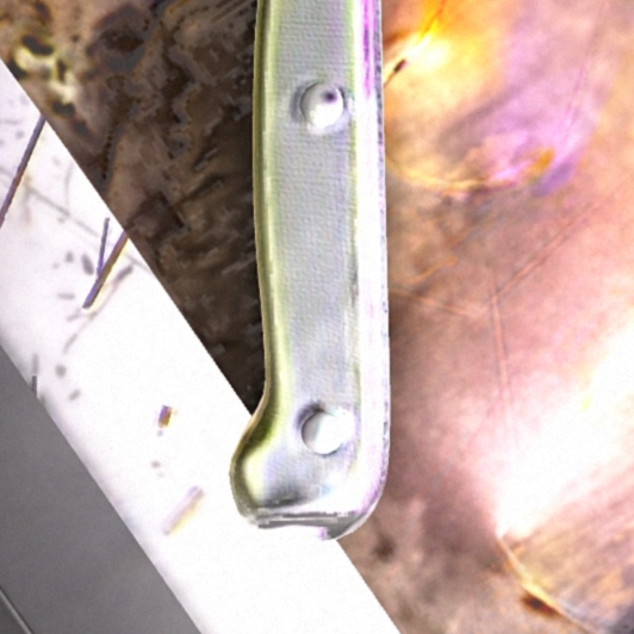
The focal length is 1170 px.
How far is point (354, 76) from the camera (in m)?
0.160
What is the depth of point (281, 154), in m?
0.161
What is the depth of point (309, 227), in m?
0.162
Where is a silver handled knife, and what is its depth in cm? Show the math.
Position in the image: (335, 465)
Endpoints: (254, 179), (384, 186)
Size in pixels = sqrt((384 - 254)^2 + (186 - 179)^2) = 130 px
Real size: about 1.8 cm
Depth = focal length * real size / size in pixels = 1170 * 1.8 / 130 = 16.2 cm
